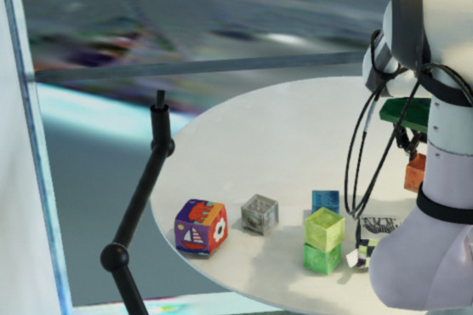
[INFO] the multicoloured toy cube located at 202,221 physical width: 11 cm
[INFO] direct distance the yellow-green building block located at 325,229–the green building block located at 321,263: 9 cm
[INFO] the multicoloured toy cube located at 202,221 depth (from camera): 187 cm
